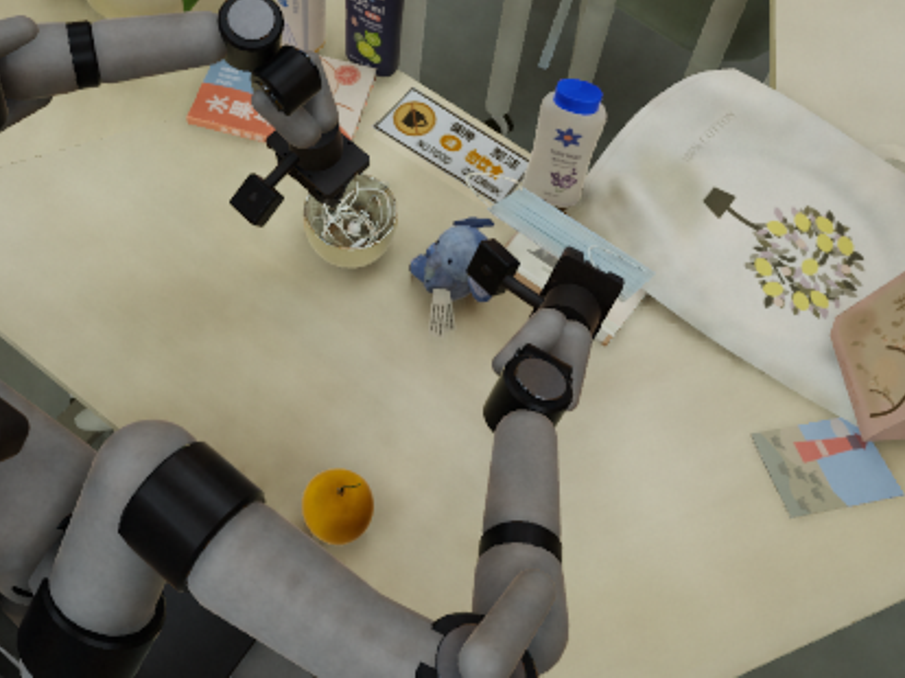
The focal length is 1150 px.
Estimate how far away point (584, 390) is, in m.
1.321
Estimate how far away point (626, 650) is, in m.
1.168
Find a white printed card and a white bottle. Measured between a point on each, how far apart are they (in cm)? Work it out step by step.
White printed card: at (460, 143), depth ~ 149.8 cm
White bottle: at (562, 138), depth ~ 133.7 cm
Gap in the image plane ~ 11.3 cm
Depth gap = 149.8 - 133.7 = 16.1 cm
Straight-line distance = sqrt(gap in the image plane**2 + depth gap**2) = sqrt(11.3**2 + 16.1**2) = 19.7 cm
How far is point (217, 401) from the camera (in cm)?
128.5
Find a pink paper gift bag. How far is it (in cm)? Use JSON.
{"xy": [899, 370], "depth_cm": 125.7}
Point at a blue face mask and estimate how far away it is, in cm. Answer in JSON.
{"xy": [602, 252], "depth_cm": 124.4}
